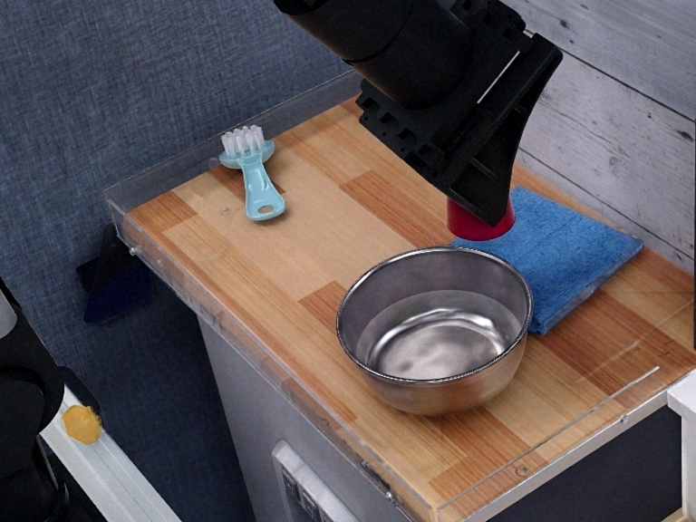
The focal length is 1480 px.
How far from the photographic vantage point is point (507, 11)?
805 mm

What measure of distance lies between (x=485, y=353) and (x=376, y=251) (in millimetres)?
130

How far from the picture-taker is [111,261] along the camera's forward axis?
43.81 inches

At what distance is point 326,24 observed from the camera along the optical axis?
74.2cm

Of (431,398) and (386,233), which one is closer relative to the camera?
(431,398)

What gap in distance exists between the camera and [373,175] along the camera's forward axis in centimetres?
105.5

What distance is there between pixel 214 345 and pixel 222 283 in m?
0.101

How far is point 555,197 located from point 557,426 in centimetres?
21.4

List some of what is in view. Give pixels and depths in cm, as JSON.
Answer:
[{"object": "metal bowl", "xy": [425, 363], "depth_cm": 89.4}, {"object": "light blue brush", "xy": [239, 147], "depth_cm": 106.4}]

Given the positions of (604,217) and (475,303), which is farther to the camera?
(604,217)

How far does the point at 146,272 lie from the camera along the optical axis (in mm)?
1134

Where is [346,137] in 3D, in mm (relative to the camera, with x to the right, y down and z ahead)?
(-1, -92, 1097)

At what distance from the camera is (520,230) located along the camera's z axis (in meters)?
0.969

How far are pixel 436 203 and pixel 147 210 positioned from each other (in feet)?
0.687

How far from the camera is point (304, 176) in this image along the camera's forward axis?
42.01 inches

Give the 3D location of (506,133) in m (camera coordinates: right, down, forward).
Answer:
(0.089, -0.072, 0.836)

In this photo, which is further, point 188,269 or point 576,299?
point 188,269

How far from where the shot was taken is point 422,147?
79.6 centimetres
